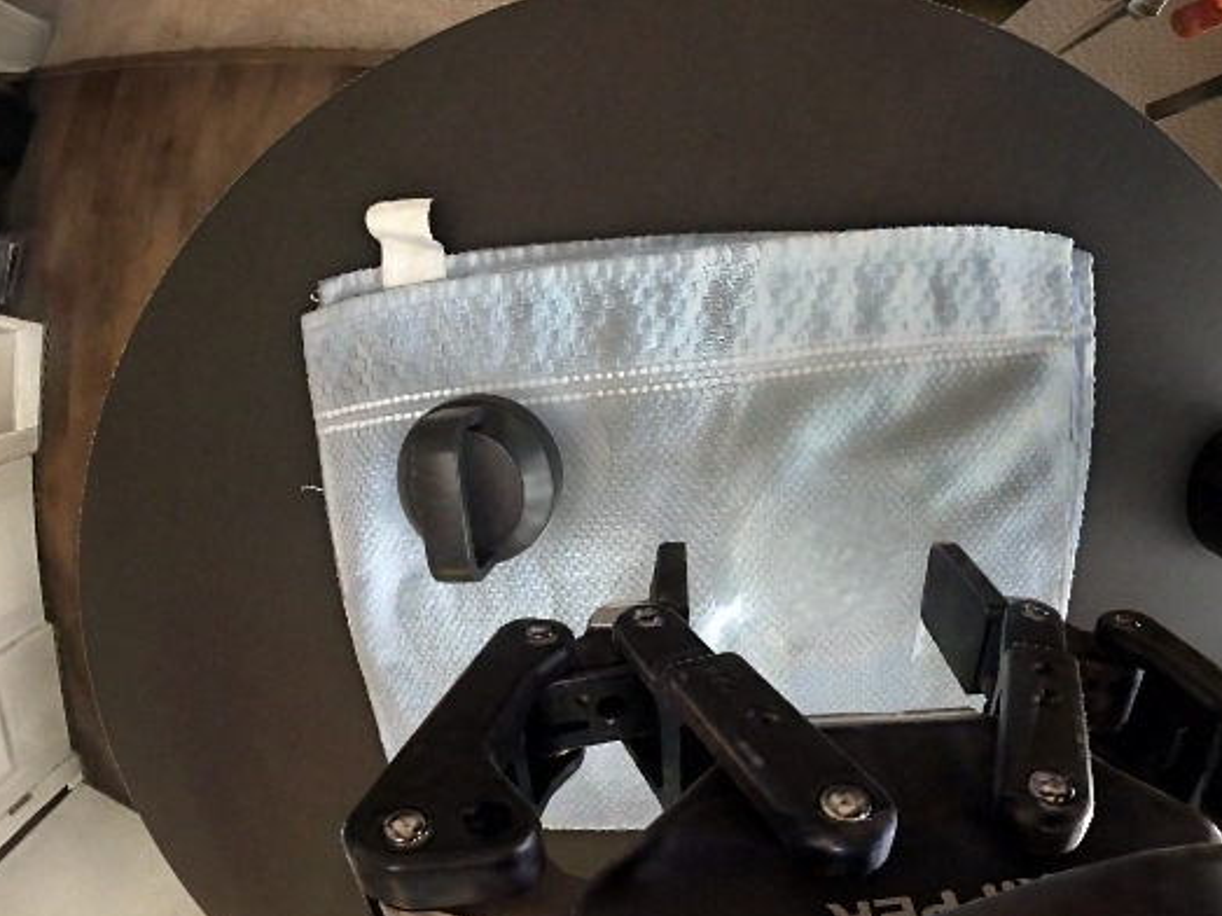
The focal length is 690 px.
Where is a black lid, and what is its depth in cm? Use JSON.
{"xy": [449, 494], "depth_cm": 25.7}
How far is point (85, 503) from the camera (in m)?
0.348
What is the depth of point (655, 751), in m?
0.117
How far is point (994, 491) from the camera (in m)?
0.340
